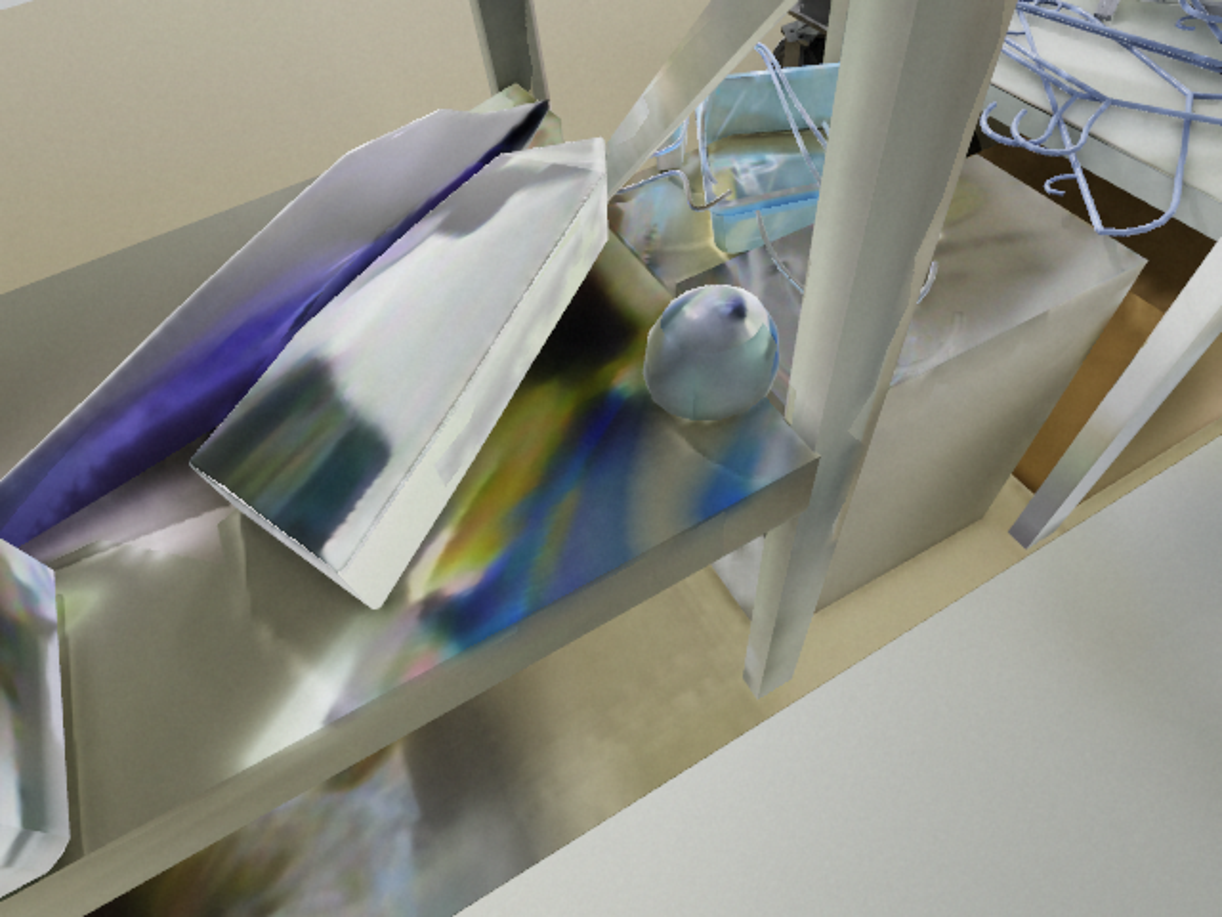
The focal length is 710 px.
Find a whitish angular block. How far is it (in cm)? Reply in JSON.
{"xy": [344, 476], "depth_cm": 36.9}
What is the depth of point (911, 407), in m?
0.58
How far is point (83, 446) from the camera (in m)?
0.45
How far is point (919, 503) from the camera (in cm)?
76.4
